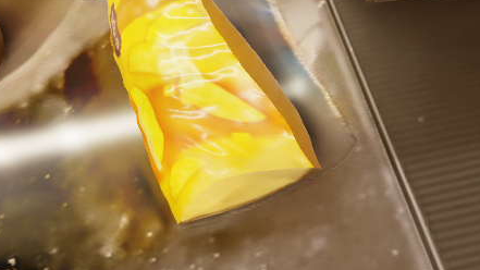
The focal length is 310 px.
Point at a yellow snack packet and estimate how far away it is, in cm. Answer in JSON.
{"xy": [247, 125], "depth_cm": 18.8}
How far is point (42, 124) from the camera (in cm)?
25.4
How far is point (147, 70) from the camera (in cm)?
21.2
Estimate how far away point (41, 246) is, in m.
0.22
